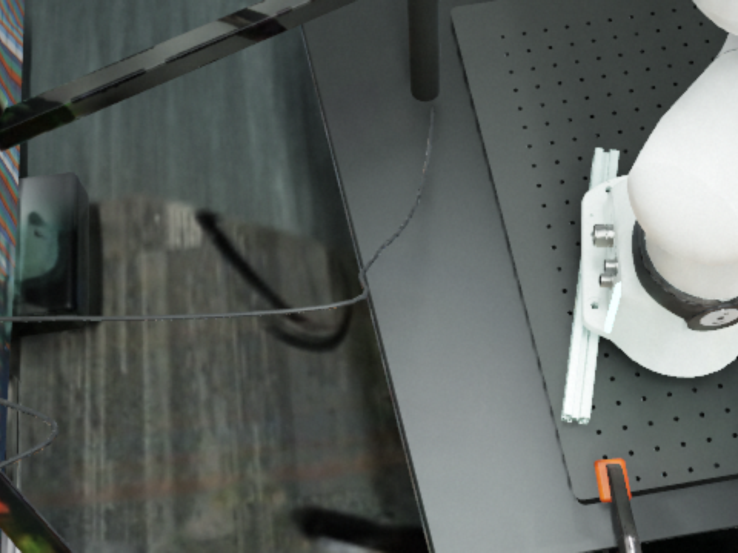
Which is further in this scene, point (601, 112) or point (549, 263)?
point (601, 112)

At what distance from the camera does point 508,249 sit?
1.133m

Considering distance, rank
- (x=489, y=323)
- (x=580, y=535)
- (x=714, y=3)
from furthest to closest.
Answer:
1. (x=489, y=323)
2. (x=580, y=535)
3. (x=714, y=3)

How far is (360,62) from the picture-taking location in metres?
1.256

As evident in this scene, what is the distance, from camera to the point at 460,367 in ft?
3.532

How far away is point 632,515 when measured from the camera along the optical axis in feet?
3.141

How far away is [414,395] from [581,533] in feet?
0.685

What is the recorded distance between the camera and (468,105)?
1.219 meters

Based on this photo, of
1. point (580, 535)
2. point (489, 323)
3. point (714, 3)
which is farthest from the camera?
point (489, 323)

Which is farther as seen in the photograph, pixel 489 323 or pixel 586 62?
pixel 586 62

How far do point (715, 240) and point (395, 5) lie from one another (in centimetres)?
70.8

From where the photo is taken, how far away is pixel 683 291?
0.894m

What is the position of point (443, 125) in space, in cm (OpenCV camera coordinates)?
(8.5, -17.2, 120.9)

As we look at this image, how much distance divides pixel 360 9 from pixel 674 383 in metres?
0.584

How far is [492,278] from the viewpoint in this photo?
111.9cm

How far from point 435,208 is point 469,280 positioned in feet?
0.311

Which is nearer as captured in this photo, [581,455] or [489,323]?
[581,455]

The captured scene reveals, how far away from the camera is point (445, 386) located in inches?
42.07

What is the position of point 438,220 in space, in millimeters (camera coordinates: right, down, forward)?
(76, -61, 1154)

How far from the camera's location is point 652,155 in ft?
2.280

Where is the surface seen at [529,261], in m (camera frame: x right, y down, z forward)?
(0.167, -0.015, 1.108)

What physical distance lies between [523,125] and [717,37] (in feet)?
0.836

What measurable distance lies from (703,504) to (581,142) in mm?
408
